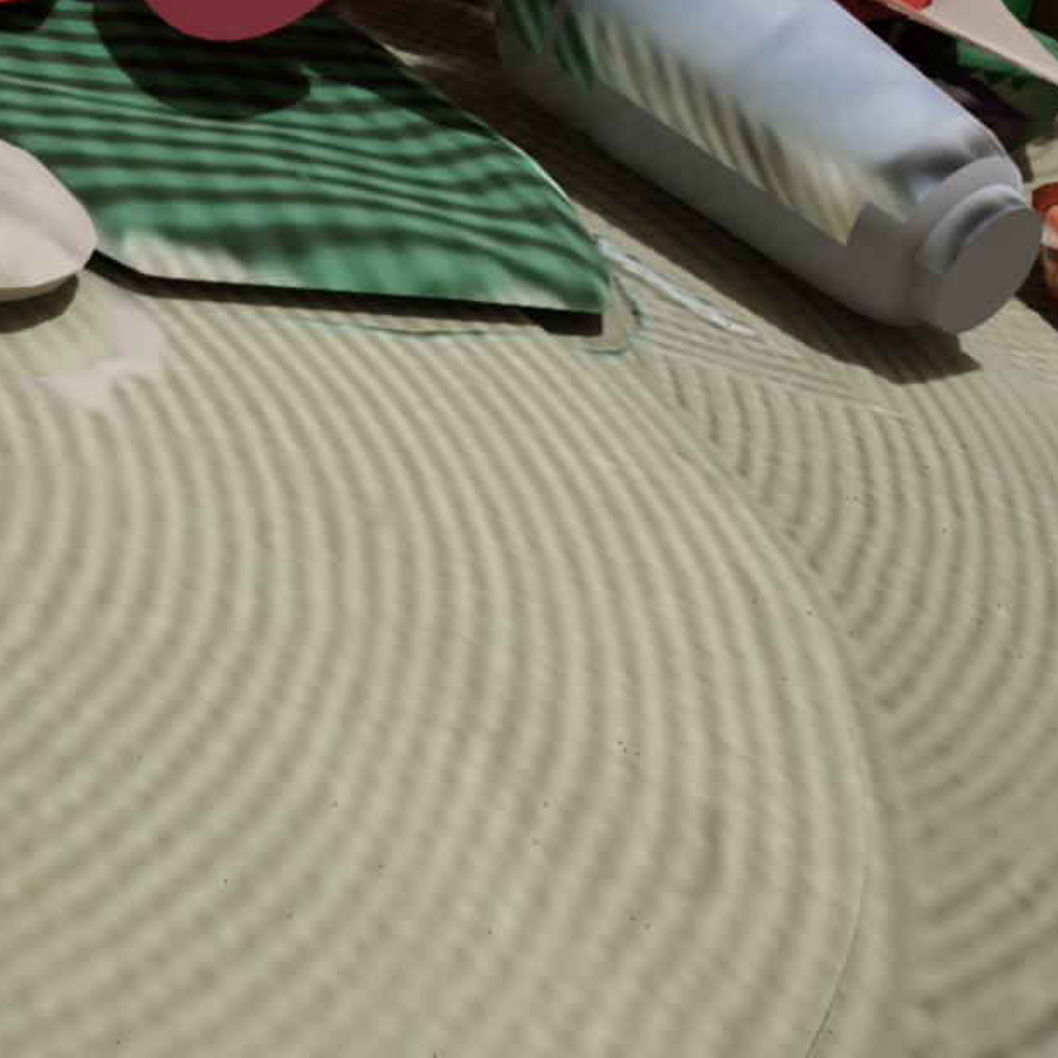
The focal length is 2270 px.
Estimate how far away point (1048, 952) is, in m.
0.285
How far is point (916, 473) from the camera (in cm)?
39.4
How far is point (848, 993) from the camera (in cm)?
26.7
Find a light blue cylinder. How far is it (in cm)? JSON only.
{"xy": [828, 169], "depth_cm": 42.5}
